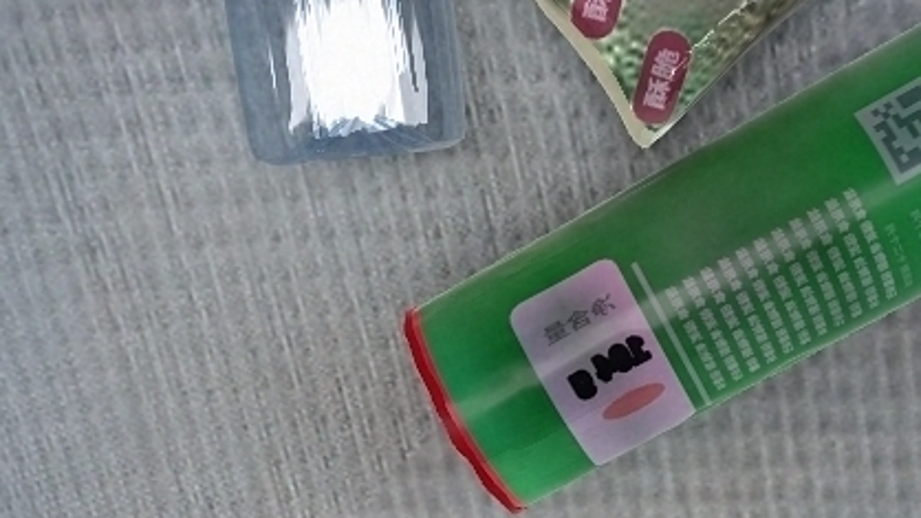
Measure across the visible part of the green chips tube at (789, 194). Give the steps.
Real span ≈ 6.3 cm
Endpoints: (749, 119), (861, 328)
Span in pixels = √((861 − 749)² + (328 − 119)²) = 237 px
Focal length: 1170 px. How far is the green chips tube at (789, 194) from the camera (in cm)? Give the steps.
Depth = focal length × real span ÷ span in pixels = 1170 × 6.3 ÷ 237 = 31.1 cm
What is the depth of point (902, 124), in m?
0.289
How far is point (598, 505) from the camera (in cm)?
37.8
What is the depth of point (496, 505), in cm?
37.8
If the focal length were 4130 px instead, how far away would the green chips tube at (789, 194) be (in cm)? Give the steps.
Depth = focal length × real span ÷ span in pixels = 4130 × 6.3 ÷ 237 = 109.8 cm
